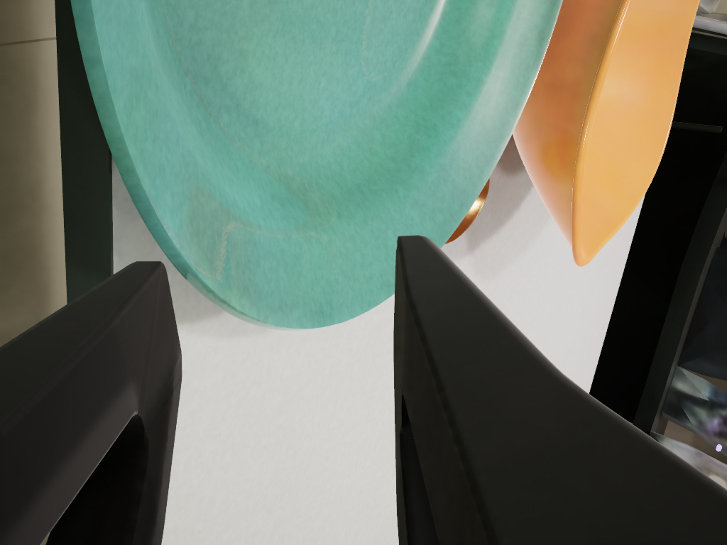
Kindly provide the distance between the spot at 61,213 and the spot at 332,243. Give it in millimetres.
Around 1035 millimetres.
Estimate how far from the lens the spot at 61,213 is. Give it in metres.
Looks like 1.193 metres.
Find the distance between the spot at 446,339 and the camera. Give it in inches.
It's 2.0 inches away.
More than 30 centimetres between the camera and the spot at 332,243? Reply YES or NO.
NO
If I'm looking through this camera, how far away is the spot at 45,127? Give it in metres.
Maybe 1.120 metres.
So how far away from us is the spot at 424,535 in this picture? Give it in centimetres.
That's 6.6 centimetres.
